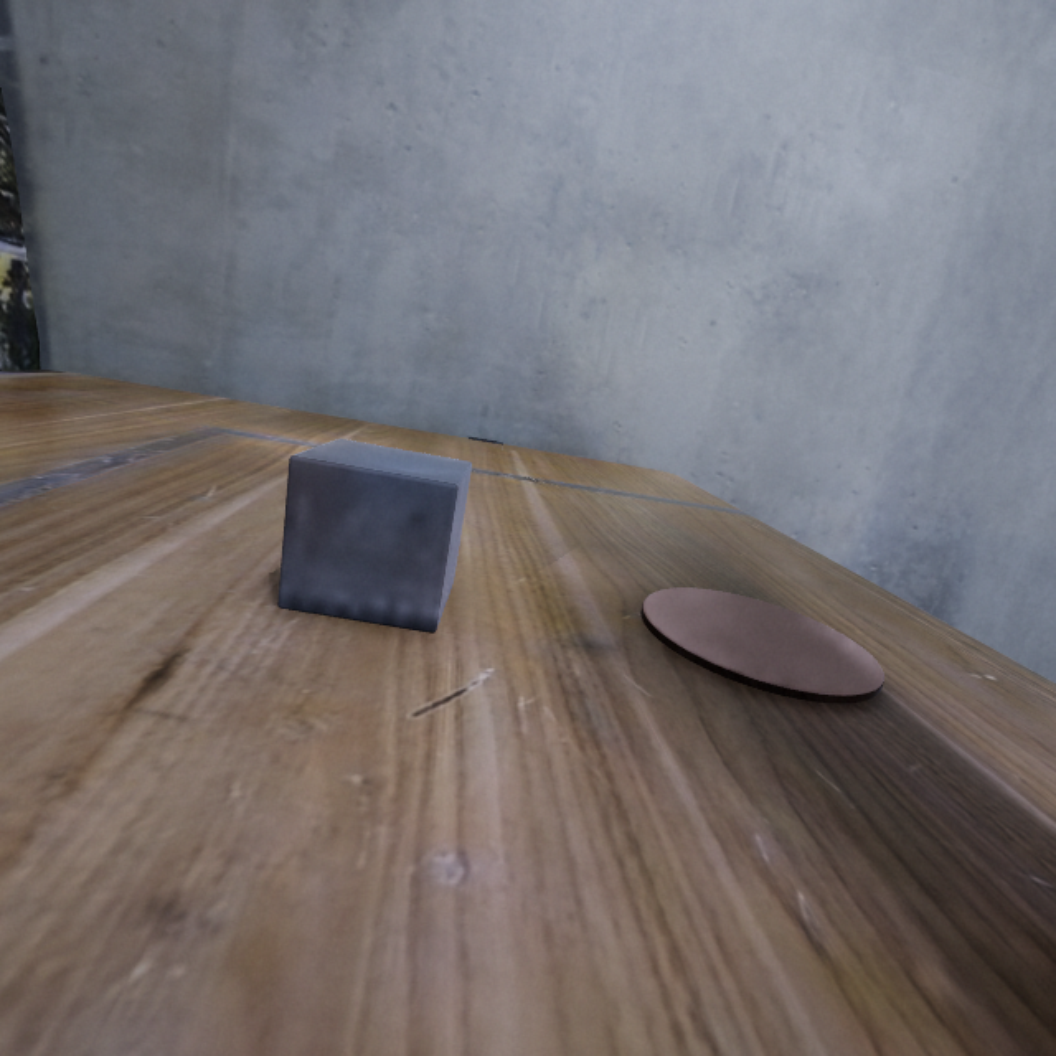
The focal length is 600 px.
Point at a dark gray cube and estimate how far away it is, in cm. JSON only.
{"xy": [373, 499], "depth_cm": 19.5}
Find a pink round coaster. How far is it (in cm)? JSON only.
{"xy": [820, 660], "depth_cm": 23.7}
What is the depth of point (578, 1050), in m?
0.087
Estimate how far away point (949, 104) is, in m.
0.711
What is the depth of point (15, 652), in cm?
15.5
